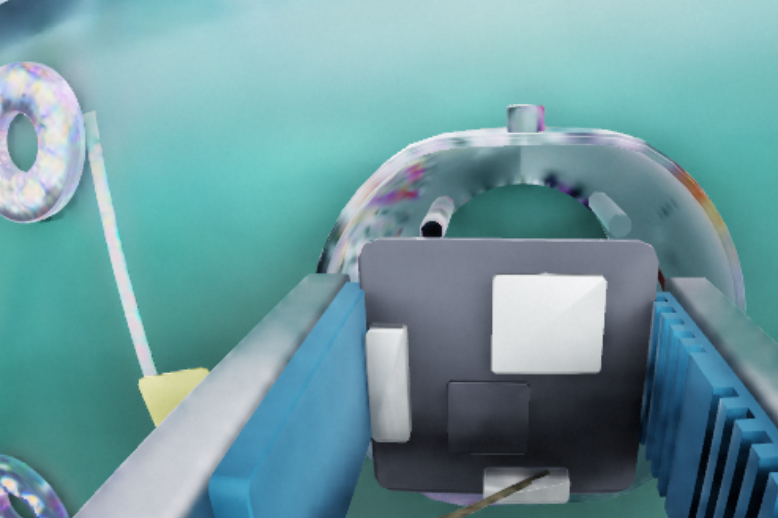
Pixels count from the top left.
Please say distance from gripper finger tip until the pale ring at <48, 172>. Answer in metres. 0.121 metres
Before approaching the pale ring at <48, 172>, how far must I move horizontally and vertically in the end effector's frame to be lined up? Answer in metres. 0.109 metres left and 0.022 metres up
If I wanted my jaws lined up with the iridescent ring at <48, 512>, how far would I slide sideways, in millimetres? 143 millimetres left
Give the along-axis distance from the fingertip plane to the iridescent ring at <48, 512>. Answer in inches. 1.8 inches
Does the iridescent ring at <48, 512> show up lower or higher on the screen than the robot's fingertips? lower
